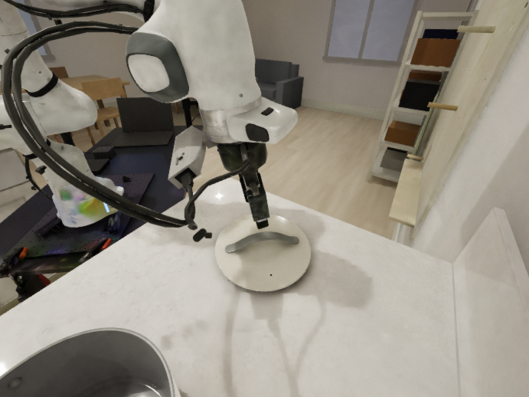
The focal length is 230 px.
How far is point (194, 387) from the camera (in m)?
0.31
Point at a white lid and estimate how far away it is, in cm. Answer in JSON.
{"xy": [246, 248], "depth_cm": 48.8}
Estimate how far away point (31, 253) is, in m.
0.68
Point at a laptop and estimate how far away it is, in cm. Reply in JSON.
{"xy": [151, 111], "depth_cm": 148.6}
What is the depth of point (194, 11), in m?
0.23
